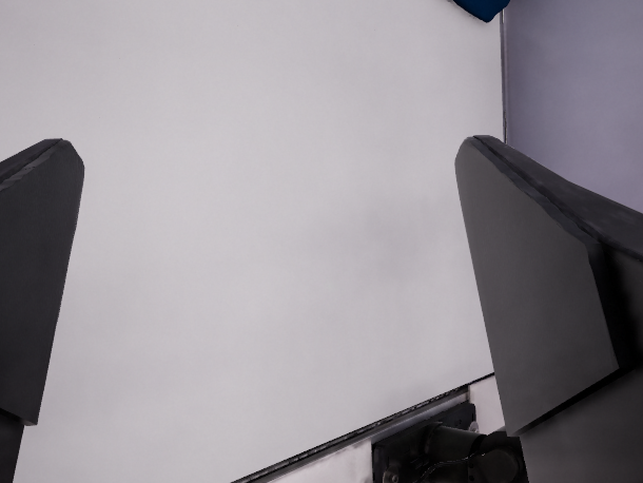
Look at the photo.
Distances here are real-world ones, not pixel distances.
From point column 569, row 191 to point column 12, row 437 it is 11.1 centimetres.
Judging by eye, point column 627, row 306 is 8.3 centimetres from the camera.
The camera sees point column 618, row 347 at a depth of 8.4 centimetres.
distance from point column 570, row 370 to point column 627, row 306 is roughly 1.8 centimetres
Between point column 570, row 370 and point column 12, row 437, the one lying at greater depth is point column 12, row 437.
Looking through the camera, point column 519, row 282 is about 11.7 centimetres away.
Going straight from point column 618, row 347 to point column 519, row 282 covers 3.4 centimetres.
